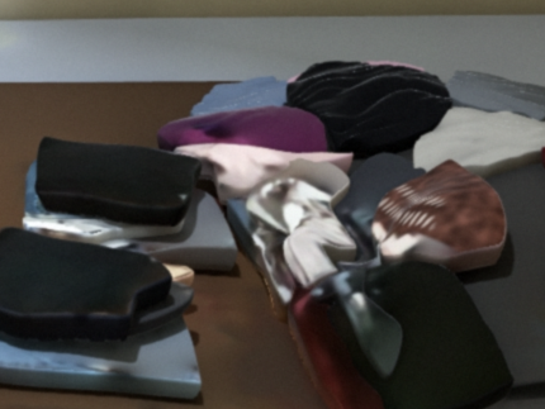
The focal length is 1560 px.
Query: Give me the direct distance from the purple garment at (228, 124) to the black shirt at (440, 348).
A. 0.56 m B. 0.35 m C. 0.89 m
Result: A. 0.56 m
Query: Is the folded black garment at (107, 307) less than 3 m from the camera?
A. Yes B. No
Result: A. Yes
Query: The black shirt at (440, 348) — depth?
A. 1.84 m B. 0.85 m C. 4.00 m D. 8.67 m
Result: A. 1.84 m
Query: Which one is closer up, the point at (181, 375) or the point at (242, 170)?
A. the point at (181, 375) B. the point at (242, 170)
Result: A. the point at (181, 375)
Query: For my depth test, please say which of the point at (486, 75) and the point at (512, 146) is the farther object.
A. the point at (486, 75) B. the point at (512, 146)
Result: A. the point at (486, 75)
